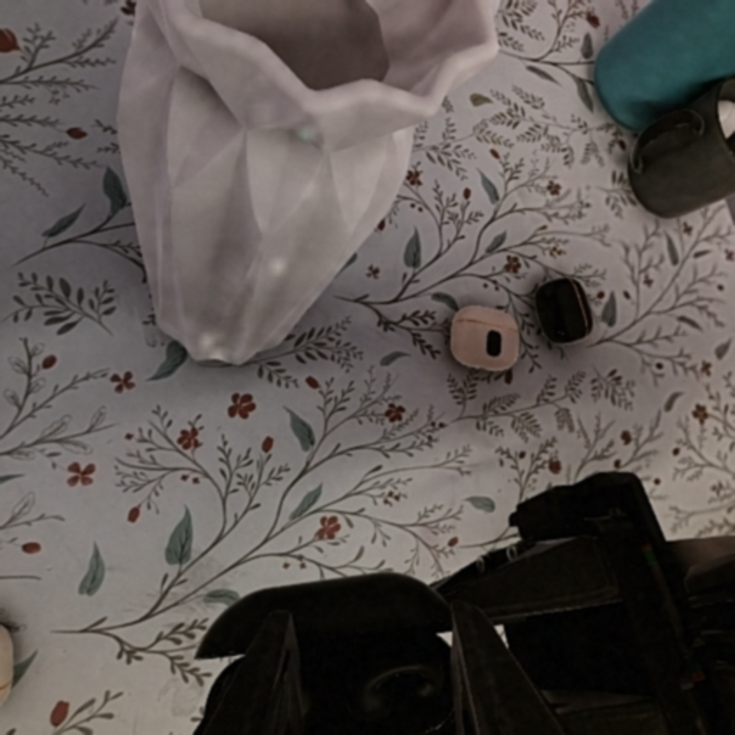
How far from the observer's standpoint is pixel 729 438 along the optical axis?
1.487 feet

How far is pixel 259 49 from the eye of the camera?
0.072 metres

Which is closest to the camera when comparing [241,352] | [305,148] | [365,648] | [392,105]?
[392,105]

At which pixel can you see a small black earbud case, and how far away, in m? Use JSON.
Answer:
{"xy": [573, 312], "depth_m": 0.374}

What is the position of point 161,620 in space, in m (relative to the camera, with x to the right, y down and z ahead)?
(-0.115, 0.142, 0.265)

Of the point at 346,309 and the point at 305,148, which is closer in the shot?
the point at 305,148

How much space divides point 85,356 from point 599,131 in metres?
0.475

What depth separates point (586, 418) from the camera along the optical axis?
394 mm

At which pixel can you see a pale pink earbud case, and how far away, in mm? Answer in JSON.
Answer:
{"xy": [475, 326], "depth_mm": 341}

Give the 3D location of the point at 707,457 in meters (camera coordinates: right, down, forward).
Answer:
(0.314, 0.083, 0.438)

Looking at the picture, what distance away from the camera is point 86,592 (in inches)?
10.03

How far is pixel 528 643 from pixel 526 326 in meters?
0.260

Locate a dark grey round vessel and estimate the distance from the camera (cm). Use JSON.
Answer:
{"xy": [698, 161], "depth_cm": 39.2}

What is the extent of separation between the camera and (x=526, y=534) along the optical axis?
0.188m

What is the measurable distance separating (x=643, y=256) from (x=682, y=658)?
0.404 meters

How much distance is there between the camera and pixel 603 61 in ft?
1.429

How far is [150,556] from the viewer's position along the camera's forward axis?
0.878 feet

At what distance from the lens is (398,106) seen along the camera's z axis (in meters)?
0.081

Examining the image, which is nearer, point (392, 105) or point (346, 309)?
point (392, 105)

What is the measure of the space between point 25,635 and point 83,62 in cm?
33.0
